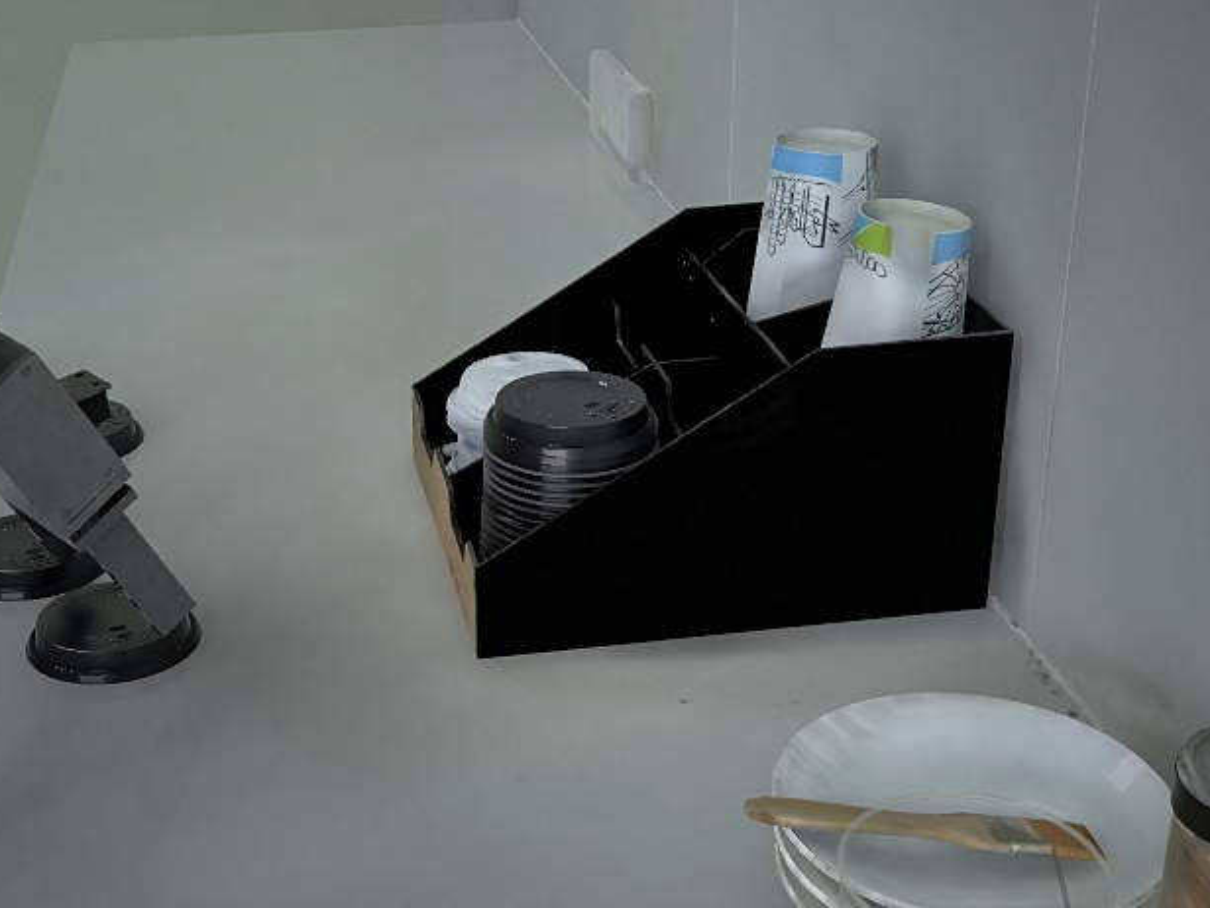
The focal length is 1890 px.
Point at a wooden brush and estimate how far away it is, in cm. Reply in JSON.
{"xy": [790, 814], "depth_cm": 72.7}
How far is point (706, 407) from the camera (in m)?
1.070
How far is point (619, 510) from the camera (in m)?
0.946
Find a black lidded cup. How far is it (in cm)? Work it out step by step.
Location: (586, 433)
Edge pixels: (487, 414), (656, 414)
Apparent size = 656 - 487 = 169 px
Actual size ≈ 8.7 cm
Depth = focal length × actual size / apparent size = 1890 × 8.7 / 169 = 97.3 cm
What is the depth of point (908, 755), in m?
0.801
